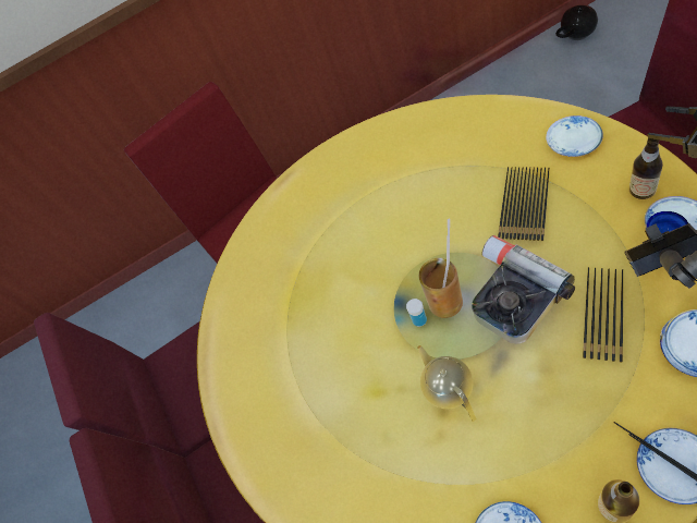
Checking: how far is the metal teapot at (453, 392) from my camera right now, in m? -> 1.50
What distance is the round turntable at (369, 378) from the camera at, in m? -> 1.69
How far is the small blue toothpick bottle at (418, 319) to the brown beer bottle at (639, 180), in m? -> 0.72
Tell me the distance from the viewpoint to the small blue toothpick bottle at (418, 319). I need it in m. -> 1.69
